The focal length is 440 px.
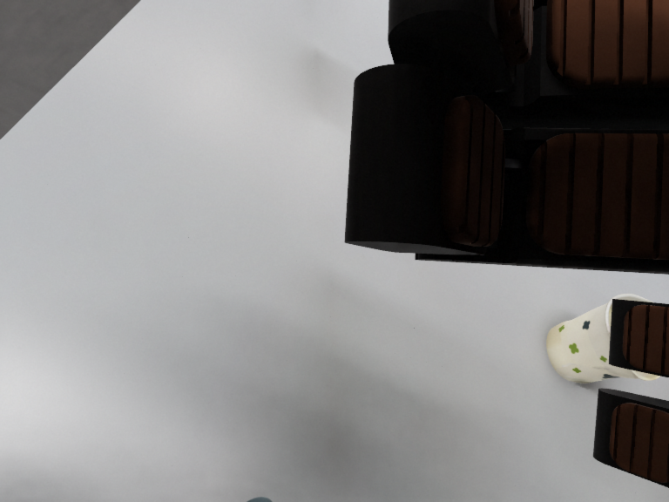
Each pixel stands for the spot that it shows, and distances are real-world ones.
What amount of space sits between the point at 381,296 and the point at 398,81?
1.028ft

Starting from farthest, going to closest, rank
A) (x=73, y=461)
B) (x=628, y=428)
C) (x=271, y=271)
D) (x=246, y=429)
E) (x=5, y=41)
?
(x=5, y=41) > (x=271, y=271) > (x=246, y=429) > (x=73, y=461) > (x=628, y=428)

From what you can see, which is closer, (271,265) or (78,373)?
(78,373)

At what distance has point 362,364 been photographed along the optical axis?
1.066 feet

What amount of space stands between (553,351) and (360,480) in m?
0.217

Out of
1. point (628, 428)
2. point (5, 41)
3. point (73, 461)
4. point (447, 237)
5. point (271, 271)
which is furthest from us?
point (5, 41)

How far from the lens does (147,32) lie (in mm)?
363

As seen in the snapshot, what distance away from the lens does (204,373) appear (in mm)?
279

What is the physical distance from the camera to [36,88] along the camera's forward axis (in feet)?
3.540

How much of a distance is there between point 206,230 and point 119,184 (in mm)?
66

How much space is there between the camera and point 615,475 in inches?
14.91

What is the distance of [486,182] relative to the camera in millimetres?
55

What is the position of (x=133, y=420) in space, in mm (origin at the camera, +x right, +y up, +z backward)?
(-116, -98, -254)

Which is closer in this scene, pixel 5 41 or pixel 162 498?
pixel 162 498

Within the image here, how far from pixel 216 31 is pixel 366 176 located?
407 mm

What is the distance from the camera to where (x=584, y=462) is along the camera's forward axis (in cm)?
37.1

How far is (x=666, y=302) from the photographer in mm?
505

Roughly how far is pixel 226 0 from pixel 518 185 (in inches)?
17.04

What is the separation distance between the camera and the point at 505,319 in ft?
1.305

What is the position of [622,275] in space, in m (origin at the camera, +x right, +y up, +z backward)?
(0.323, -0.028, -0.491)

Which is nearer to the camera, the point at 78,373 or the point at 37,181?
the point at 78,373

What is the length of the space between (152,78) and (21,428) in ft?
0.851

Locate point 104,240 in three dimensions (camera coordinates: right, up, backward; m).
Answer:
(-0.150, 0.007, -0.286)
